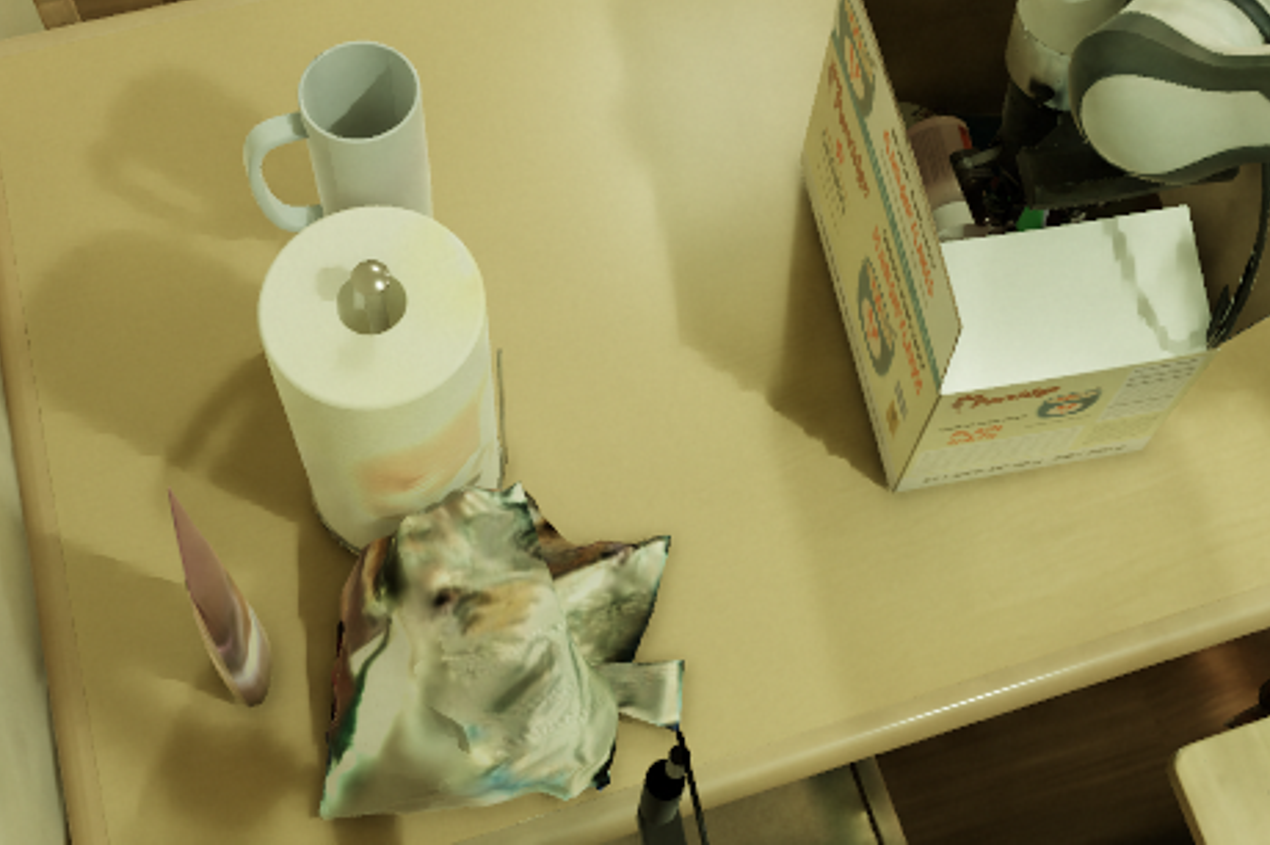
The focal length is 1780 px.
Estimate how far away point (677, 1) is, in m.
1.55
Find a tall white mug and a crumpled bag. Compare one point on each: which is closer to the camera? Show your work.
Tall white mug: pixel (374, 120), depth ≈ 129.6 cm
Crumpled bag: pixel (531, 614), depth ≈ 114.5 cm
Depths: 114.5 < 129.6
Answer: crumpled bag
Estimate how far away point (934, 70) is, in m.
1.38
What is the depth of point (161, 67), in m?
1.49
